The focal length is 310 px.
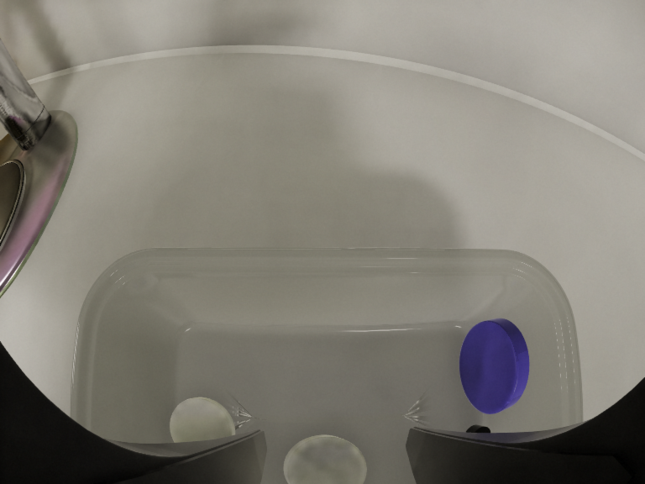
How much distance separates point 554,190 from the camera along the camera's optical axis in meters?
0.17

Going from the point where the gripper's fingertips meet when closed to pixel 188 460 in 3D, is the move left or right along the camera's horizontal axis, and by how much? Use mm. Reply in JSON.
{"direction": "left", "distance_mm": 29}

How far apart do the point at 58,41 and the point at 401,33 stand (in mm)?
373

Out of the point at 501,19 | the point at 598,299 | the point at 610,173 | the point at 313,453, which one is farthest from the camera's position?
the point at 610,173

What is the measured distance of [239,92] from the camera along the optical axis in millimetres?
201

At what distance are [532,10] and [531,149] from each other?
4.29 inches

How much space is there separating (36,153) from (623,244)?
499mm

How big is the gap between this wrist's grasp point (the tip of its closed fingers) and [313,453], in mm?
14

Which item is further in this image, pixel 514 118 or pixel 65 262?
pixel 514 118

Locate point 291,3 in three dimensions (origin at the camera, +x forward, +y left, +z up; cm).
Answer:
(18.4, 2.3, 18.2)

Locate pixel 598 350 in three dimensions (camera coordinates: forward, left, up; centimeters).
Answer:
(12.2, -16.6, -6.5)

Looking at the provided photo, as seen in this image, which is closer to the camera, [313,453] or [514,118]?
[313,453]

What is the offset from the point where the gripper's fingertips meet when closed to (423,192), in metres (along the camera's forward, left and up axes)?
(0.068, -0.051, 0.101)

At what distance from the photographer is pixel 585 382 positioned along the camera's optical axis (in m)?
0.12

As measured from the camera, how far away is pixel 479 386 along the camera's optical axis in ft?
0.34

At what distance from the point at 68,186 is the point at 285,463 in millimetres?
226

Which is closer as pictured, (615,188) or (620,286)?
(620,286)

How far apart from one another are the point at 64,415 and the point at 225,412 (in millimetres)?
107

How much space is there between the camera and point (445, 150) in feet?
0.58

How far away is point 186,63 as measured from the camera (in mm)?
223

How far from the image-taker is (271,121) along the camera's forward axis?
0.611ft

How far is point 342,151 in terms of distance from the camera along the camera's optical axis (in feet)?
0.57

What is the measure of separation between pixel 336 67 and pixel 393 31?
2.15 inches

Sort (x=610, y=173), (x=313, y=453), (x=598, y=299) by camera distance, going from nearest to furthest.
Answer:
(x=313, y=453) → (x=598, y=299) → (x=610, y=173)

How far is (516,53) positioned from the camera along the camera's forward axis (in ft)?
0.58

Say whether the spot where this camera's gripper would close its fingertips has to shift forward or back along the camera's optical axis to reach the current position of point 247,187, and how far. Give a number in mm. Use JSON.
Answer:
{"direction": "forward", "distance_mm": 68}

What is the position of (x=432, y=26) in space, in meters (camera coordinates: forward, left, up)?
(0.180, -0.083, 0.162)
